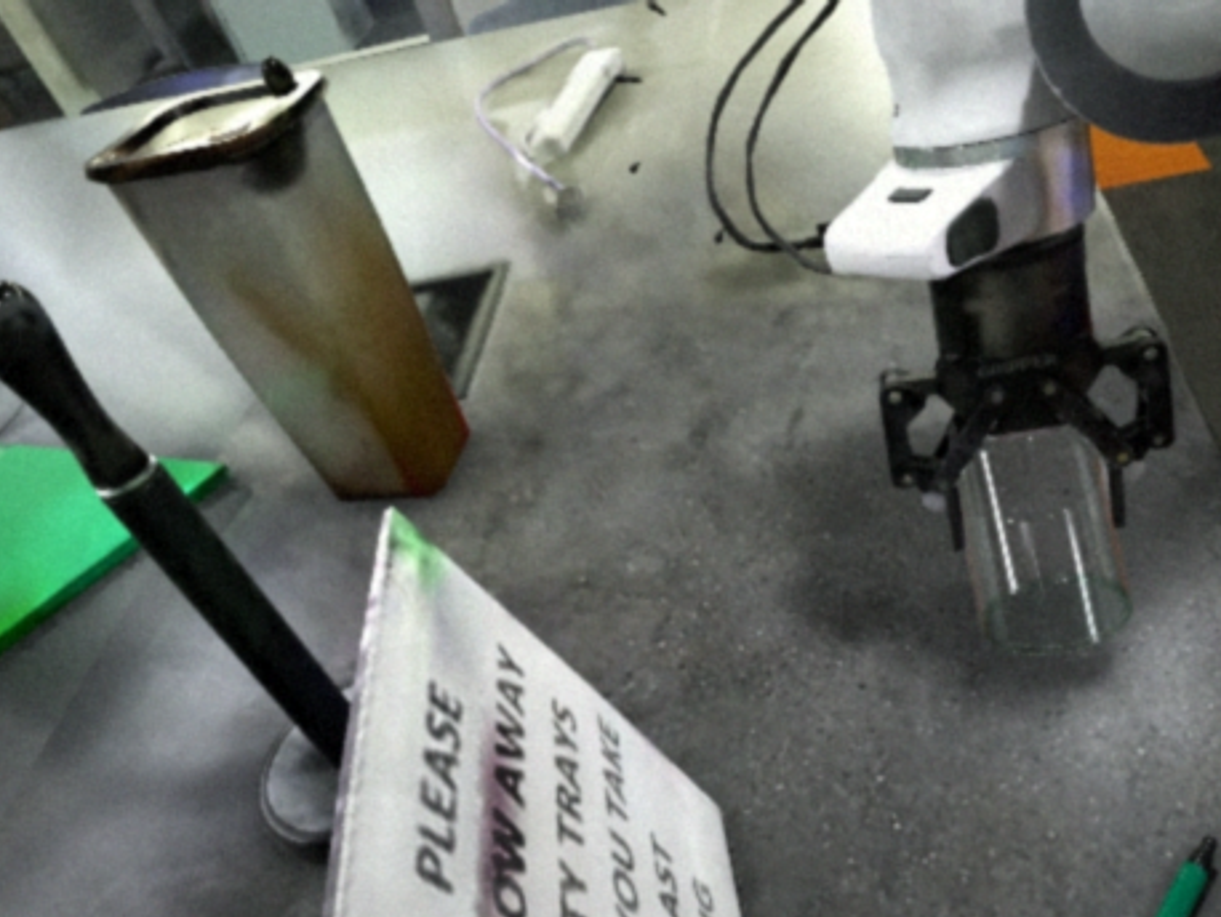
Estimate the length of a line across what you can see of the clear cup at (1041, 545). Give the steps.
Actual size ≈ 7.5 cm
Edges: (967, 562), (1114, 529)
Apparent size = sqrt((1114 - 967)^2 + (562 - 529)^2) = 151 px
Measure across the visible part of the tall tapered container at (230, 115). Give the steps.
Actual size ≈ 15.0 cm
Edges: (89, 181), (322, 74)
Apparent size = sqrt((322 - 89)^2 + (181 - 74)^2) = 256 px
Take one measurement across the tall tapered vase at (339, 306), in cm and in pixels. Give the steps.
Actual size ≈ 12.9 cm
Edges: (229, 357), (404, 277)
Apparent size = sqrt((404 - 229)^2 + (357 - 277)^2) = 192 px
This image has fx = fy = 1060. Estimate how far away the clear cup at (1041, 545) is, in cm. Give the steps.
Distance = focal length * actual size / apparent size = 1060 * 7.5 / 151 = 52.6 cm
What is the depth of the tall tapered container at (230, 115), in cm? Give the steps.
Distance = focal length * actual size / apparent size = 1060 * 15.0 / 256 = 62.1 cm
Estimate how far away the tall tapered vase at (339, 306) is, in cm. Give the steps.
Distance = focal length * actual size / apparent size = 1060 * 12.9 / 192 = 71.2 cm
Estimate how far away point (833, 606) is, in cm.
64.3
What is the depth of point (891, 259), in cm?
44.3
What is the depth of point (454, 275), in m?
1.068
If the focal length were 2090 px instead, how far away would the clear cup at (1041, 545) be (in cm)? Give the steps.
Distance = focal length * actual size / apparent size = 2090 * 7.5 / 151 = 103.8 cm
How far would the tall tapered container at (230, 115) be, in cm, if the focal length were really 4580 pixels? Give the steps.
Distance = focal length * actual size / apparent size = 4580 * 15.0 / 256 = 268.4 cm
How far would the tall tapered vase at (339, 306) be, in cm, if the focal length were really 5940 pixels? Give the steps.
Distance = focal length * actual size / apparent size = 5940 * 12.9 / 192 = 399.1 cm
